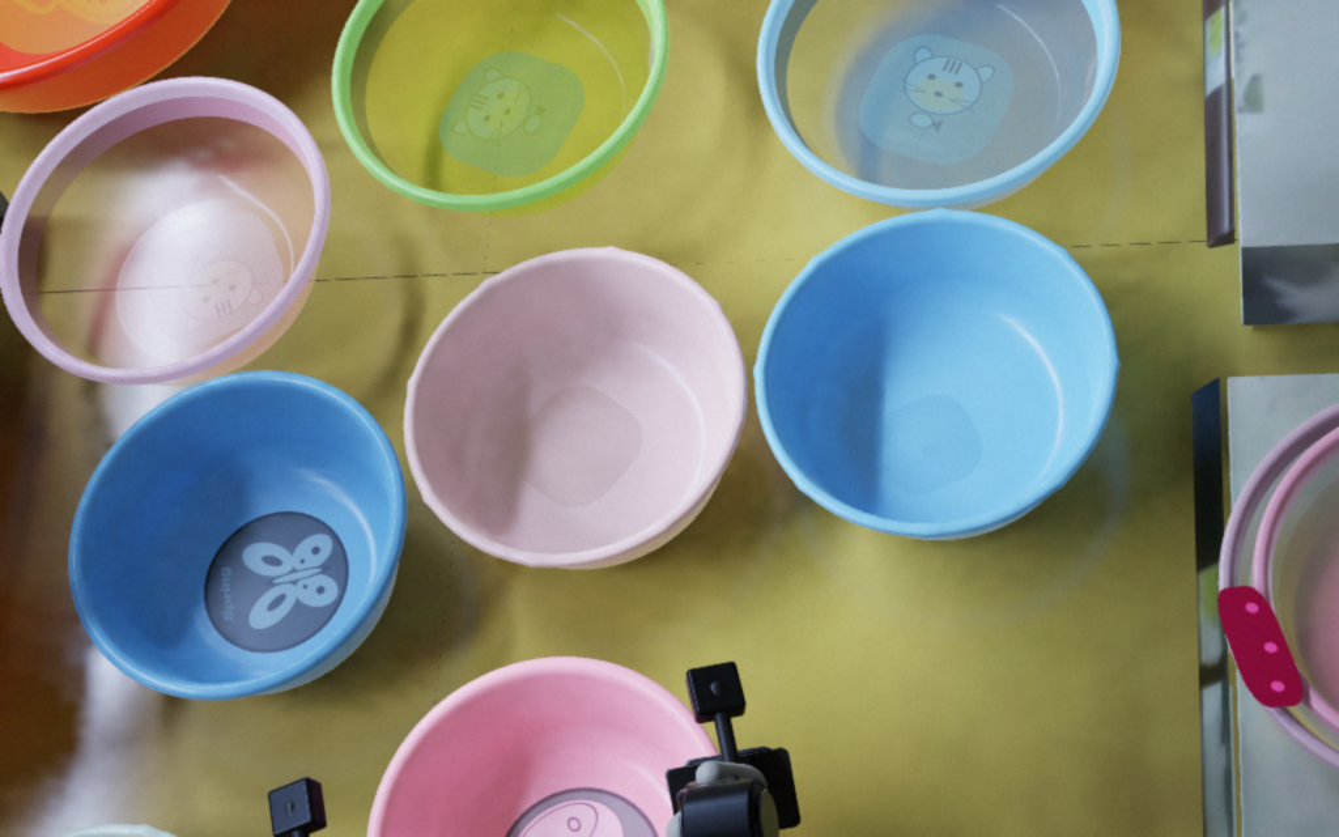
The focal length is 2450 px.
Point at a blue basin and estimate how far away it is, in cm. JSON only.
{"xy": [305, 552], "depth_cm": 254.5}
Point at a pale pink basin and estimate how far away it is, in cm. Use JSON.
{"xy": [539, 462], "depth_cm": 253.3}
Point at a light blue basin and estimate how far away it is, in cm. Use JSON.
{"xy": [1007, 364], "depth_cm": 247.0}
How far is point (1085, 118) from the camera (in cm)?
242.9
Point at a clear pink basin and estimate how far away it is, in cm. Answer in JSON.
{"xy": [144, 198], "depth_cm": 277.6}
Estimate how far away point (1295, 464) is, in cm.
208.2
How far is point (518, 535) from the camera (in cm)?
249.4
